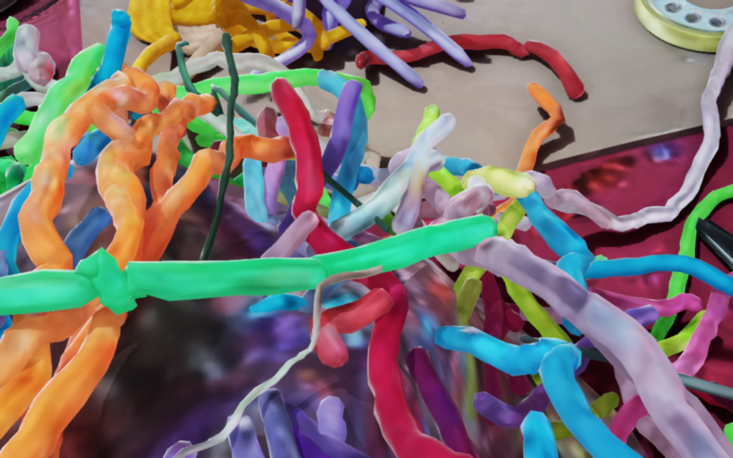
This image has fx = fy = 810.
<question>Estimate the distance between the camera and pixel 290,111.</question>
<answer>Approx. 0.174 m.</answer>
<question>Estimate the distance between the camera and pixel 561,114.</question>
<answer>Approx. 0.294 m.</answer>
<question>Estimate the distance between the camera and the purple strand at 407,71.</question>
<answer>Approx. 0.322 m.</answer>
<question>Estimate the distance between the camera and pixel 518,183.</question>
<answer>Approx. 0.180 m.</answer>
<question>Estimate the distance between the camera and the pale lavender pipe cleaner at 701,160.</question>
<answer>Approx. 0.286 m.</answer>
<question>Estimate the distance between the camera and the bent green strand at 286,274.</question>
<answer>Approx. 0.135 m.</answer>
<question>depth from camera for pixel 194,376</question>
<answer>Approx. 0.145 m.</answer>
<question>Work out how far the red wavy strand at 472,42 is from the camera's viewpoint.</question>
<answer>Approx. 0.332 m.</answer>
